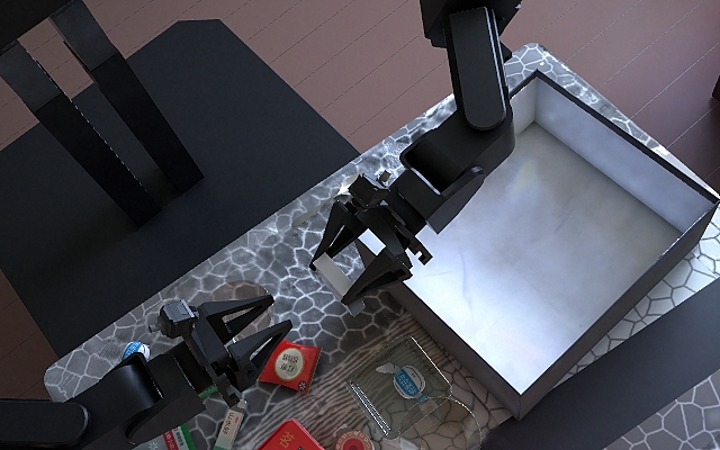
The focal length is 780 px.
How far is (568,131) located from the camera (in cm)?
105.8

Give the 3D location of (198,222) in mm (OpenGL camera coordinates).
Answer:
(-279, 5, -1351)

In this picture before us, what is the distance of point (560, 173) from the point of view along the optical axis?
1072 millimetres

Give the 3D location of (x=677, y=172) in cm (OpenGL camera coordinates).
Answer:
(37.5, 6.2, -92.3)

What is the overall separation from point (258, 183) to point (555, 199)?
1.773 feet

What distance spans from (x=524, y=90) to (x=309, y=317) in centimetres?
41.3

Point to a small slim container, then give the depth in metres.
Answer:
[227,430], 0.980 metres

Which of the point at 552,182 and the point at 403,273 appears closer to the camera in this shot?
the point at 403,273

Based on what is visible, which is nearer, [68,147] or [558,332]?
[558,332]

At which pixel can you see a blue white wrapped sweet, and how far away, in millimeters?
[407, 381], 950 millimeters

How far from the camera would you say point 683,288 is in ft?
3.208

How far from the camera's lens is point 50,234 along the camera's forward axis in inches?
54.69

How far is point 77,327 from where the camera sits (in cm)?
129.7

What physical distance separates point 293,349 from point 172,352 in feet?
0.760

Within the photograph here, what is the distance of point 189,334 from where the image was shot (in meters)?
0.761

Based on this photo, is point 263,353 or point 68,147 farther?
point 68,147

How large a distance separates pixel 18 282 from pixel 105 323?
0.629ft

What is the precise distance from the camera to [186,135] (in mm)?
1438

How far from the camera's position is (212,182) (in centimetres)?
138.2
